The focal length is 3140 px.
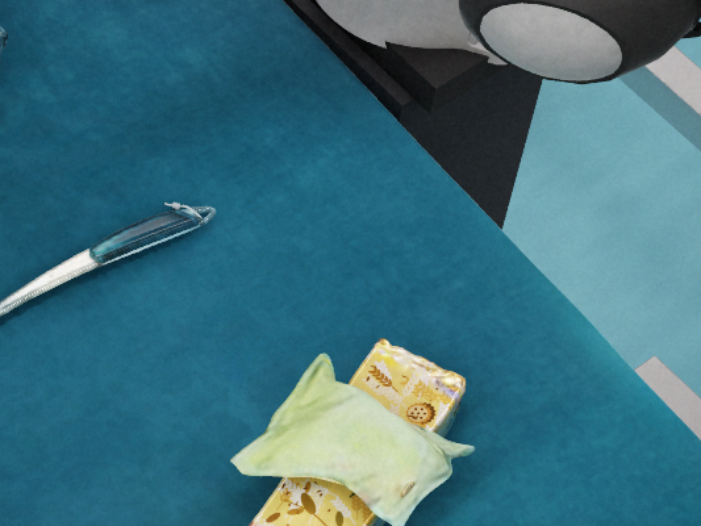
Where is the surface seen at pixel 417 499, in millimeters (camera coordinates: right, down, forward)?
(37, 130, 1724)

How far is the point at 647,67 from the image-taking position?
9.091 feet

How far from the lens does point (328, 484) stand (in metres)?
1.738

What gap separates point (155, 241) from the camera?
6.103 ft

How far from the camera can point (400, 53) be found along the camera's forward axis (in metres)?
1.958

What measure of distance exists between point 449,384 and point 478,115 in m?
0.317

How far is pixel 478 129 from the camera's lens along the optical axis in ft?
6.792

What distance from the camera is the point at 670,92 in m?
2.763

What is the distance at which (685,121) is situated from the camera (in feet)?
9.074

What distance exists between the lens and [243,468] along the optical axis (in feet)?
5.628

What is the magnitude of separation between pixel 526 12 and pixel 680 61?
1386 millimetres

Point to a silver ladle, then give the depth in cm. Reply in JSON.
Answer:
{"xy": [162, 232], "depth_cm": 186.2}

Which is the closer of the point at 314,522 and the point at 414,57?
the point at 314,522

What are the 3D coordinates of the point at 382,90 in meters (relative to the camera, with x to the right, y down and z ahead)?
(0.020, -0.109, 1.974)

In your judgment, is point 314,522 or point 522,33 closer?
point 522,33

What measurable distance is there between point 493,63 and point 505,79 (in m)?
0.077

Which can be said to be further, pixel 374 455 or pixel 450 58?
pixel 450 58
